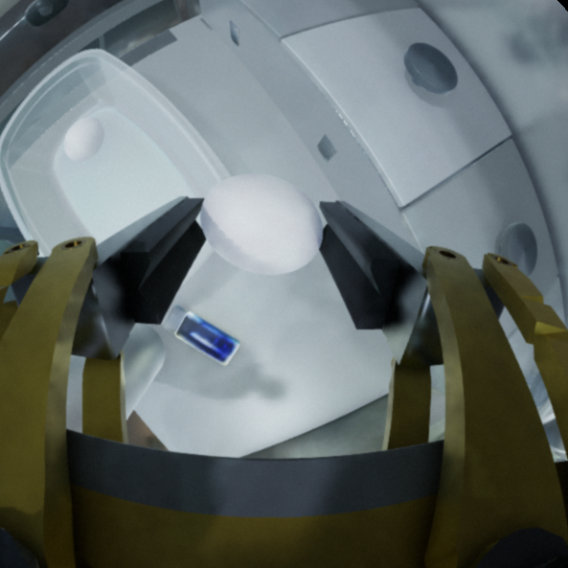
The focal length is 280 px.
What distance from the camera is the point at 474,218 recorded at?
7.56 inches

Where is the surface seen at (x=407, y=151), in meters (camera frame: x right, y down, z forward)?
(0.091, -0.095, 0.178)

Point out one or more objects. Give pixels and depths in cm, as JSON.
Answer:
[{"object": "blue lighter", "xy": [228, 345], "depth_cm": 26.6}, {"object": "white egg", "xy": [238, 229], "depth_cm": 10.2}]

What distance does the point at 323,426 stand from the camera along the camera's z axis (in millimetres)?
289

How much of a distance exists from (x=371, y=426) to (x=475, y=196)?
0.758 feet

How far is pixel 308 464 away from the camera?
1.9 cm

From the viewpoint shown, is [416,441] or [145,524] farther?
[416,441]

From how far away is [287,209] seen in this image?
10.2 cm

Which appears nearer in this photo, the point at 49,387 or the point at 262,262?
the point at 49,387

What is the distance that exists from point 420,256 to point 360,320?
0.02 metres

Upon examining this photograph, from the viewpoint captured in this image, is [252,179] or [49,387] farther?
[252,179]

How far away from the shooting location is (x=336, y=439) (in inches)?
10.04

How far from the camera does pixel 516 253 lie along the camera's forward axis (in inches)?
6.75

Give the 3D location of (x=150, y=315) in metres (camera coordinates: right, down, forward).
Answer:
(-0.034, 0.008, 0.066)

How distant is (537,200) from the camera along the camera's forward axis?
0.658 ft

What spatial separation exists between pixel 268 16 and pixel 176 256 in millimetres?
215

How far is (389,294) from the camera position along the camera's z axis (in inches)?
2.68

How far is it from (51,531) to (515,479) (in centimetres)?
3.1
